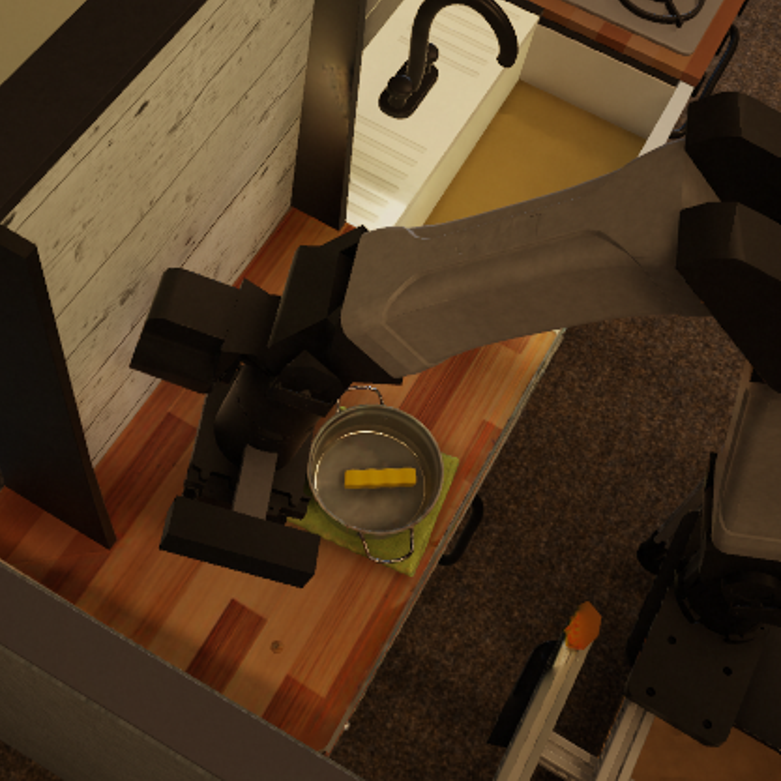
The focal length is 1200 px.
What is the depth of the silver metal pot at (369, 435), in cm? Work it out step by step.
Actual size ≈ 9.7 cm
Edge pixels: (317, 432), (427, 514)
Size in pixels = √((427 − 317)² + (514 − 432)²) = 137 px
Depth = focal length × actual size ÷ size in pixels = 1200 × 9.7 ÷ 137 = 85.0 cm
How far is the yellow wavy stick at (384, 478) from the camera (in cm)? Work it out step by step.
Actual size ≈ 5.1 cm
Edge pixels: (345, 478), (415, 478)
Size in pixels = 415 − 345 = 70 px
Depth = focal length × actual size ÷ size in pixels = 1200 × 5.1 ÷ 70 = 87.4 cm
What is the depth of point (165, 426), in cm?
90.0
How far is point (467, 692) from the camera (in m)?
1.33
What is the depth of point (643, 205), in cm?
51.2
